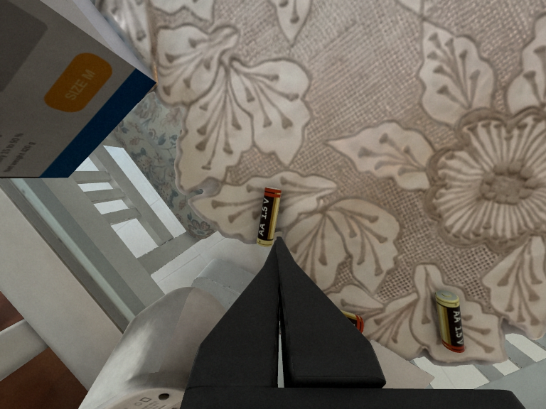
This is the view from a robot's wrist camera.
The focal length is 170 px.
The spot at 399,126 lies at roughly 135 mm from the camera.
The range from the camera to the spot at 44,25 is 82 mm.
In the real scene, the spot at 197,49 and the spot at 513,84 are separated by 238 mm, point to point.
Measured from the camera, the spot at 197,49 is 138 mm away.
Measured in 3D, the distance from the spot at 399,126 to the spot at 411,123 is 9 mm.
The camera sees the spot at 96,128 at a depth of 143 mm.
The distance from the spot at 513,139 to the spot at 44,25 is 297 mm.
